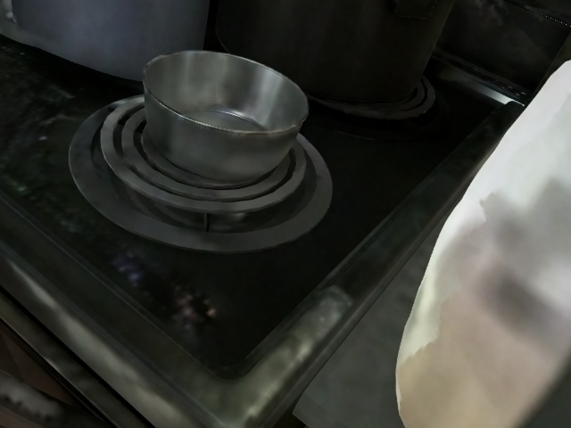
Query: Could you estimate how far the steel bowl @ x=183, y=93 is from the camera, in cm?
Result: 38.0 centimeters
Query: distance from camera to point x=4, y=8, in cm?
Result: 43.5 centimeters
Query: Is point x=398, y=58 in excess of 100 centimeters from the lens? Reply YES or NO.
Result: NO
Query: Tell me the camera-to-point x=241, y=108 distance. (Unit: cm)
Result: 39.7 centimeters
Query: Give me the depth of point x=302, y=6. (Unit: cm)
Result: 41.2 centimeters
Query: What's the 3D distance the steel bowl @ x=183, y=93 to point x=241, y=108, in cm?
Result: 4.6 centimeters
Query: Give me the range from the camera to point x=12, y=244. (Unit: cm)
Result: 25.3 centimeters
